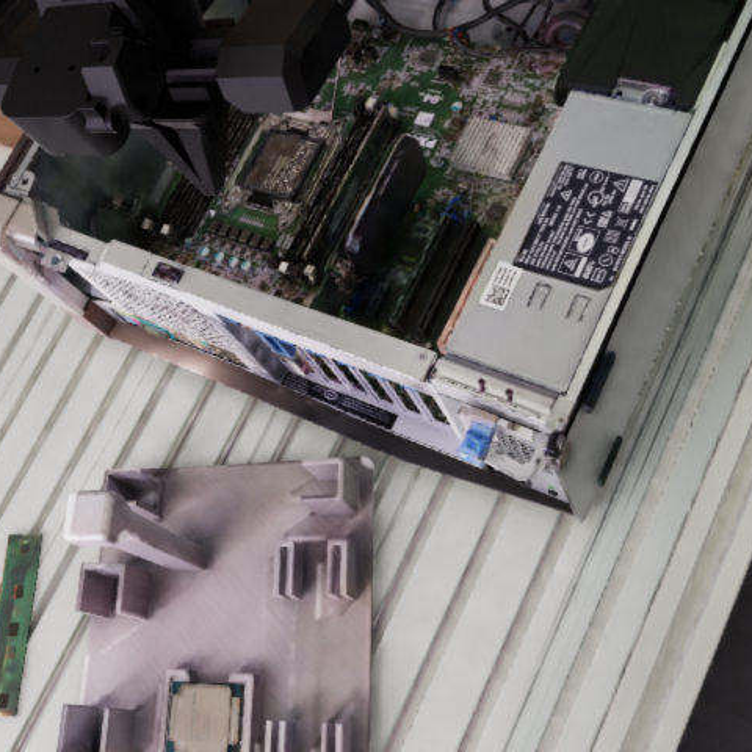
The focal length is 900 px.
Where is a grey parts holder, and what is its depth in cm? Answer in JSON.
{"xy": [157, 608], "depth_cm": 64.2}
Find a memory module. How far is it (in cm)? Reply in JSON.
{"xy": [14, 592], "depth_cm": 69.5}
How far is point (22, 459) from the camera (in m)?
0.74
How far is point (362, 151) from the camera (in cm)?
66.6
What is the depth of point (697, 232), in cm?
55.4
